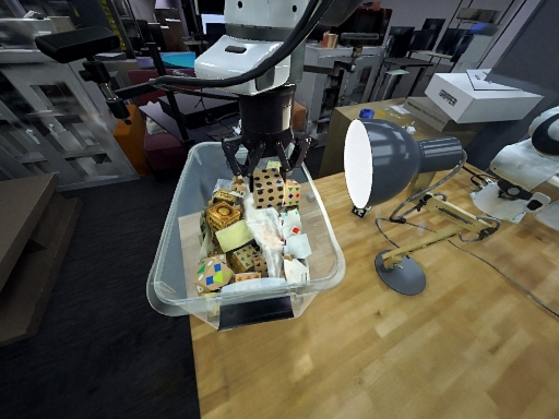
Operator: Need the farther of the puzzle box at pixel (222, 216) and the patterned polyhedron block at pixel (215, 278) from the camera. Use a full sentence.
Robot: Of the puzzle box at pixel (222, 216) and the patterned polyhedron block at pixel (215, 278), the camera is farther from the puzzle box.
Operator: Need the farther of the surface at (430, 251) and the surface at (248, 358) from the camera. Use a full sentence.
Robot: Of the surface at (430, 251) and the surface at (248, 358), the camera is farther from the surface at (430, 251).
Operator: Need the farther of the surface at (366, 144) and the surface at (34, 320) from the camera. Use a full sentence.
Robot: Of the surface at (366, 144) and the surface at (34, 320), the camera is farther from the surface at (34, 320).
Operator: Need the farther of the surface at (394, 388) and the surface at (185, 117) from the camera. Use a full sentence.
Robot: Of the surface at (394, 388) and the surface at (185, 117), the camera is farther from the surface at (185, 117).
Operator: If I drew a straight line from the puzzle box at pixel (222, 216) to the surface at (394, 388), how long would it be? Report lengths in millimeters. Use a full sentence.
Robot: The distance of the puzzle box at pixel (222, 216) from the surface at (394, 388) is about 546 mm.
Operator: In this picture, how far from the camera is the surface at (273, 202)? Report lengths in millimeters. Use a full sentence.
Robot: The camera depth at the surface at (273, 202) is 355 mm.
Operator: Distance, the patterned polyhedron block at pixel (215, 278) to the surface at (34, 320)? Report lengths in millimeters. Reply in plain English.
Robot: Straight-line distance, the patterned polyhedron block at pixel (215, 278) to the surface at (34, 320): 1505 mm.
